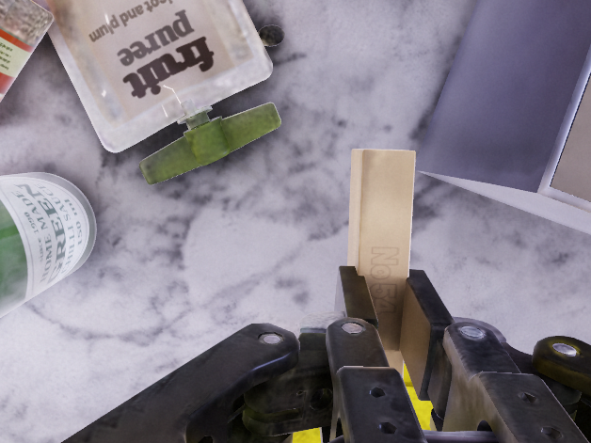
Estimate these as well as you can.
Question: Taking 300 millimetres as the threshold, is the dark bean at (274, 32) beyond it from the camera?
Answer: Nope.

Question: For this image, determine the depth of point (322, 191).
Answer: 254 millimetres.

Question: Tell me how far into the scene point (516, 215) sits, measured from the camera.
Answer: 260 millimetres.

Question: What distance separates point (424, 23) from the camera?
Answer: 247 millimetres.

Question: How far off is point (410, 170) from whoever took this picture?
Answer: 155 millimetres.

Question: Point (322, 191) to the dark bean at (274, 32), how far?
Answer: 71 millimetres.

